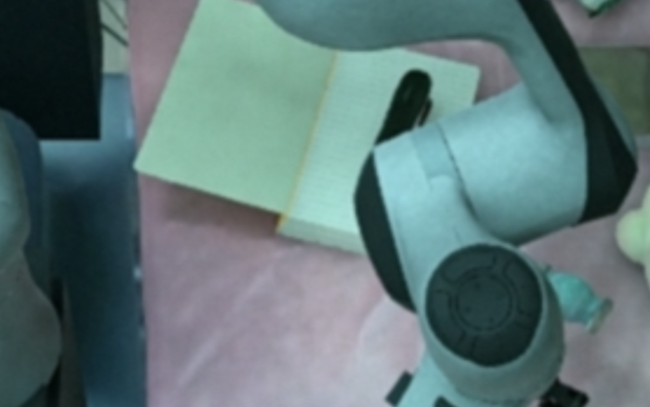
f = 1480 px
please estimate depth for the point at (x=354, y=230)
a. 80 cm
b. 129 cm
b
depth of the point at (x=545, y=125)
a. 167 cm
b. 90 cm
b
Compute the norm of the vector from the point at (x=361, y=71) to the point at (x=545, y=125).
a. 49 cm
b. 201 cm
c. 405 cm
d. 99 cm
a
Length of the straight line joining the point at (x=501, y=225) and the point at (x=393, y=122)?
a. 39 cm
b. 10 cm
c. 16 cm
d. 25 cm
a
